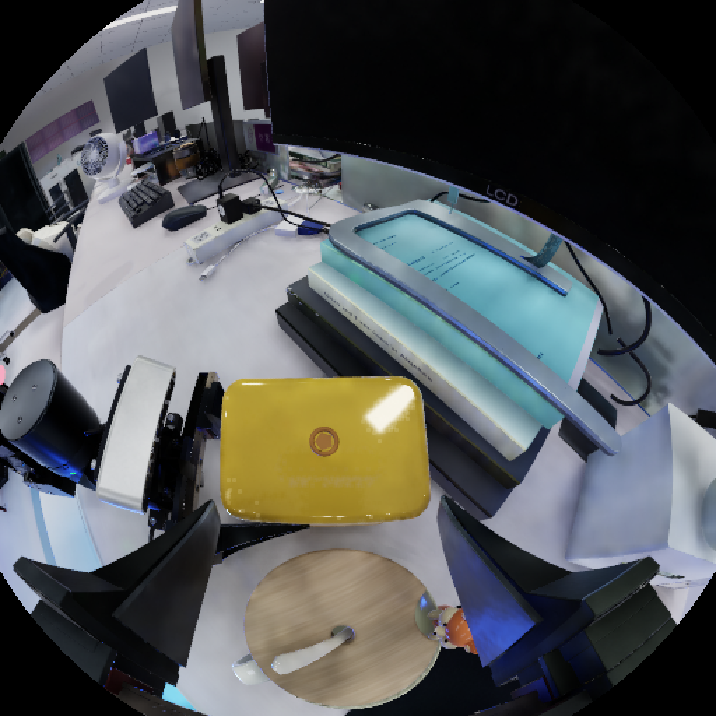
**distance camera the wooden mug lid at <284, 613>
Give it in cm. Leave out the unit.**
10.1

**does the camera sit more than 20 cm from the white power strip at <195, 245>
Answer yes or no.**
yes

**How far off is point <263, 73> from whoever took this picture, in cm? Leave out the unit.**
47.2

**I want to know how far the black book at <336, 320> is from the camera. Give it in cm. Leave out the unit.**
26.0

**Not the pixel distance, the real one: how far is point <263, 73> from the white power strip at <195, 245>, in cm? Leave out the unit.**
60.3

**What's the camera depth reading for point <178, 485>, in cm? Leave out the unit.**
14.8

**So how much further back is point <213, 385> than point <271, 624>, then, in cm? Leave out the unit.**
8.5

